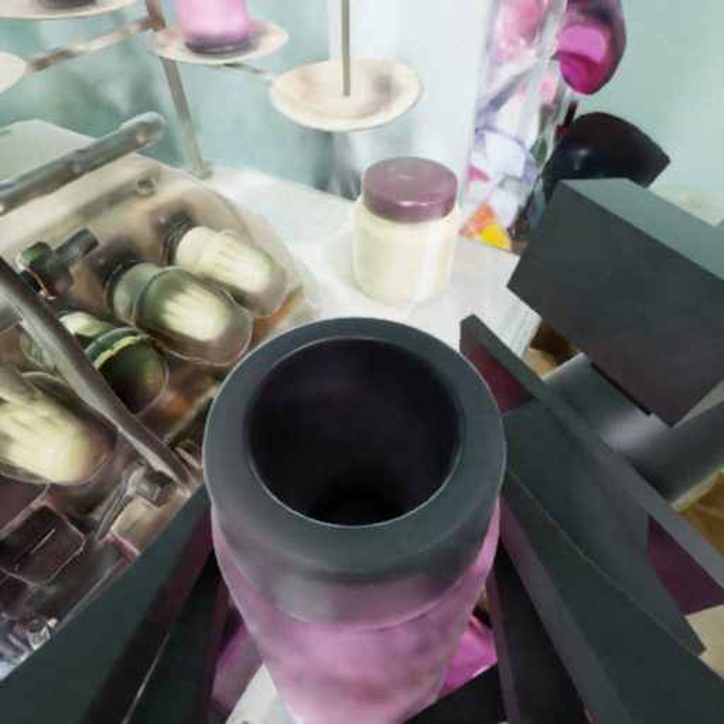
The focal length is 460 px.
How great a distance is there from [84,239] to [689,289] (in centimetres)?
13.2

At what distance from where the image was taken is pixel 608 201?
8.3 cm

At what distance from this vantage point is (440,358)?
0.07 meters

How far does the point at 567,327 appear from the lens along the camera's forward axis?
0.09 metres

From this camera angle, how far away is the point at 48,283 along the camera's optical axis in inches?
4.36

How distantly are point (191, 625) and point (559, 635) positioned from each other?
2.70 inches

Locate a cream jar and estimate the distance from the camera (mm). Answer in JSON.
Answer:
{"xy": [413, 270], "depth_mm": 396}

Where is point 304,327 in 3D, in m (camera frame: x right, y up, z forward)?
(-0.010, 0.006, 0.078)

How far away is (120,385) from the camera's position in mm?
140

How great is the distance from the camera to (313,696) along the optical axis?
3.87 inches

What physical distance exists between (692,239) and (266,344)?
0.239 feet

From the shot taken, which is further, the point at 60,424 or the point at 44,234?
the point at 44,234

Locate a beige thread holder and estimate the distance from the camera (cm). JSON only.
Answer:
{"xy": [379, 101], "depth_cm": 37.5}

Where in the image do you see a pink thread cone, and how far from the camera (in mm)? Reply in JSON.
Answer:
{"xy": [321, 447], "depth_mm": 100}

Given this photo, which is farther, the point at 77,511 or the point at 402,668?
the point at 77,511

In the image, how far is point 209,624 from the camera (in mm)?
93

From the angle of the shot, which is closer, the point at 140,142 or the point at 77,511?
the point at 140,142

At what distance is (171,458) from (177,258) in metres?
0.08

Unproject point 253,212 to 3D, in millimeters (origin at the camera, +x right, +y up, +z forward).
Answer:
(-54, 74, 231)

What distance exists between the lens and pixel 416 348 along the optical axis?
0.245ft
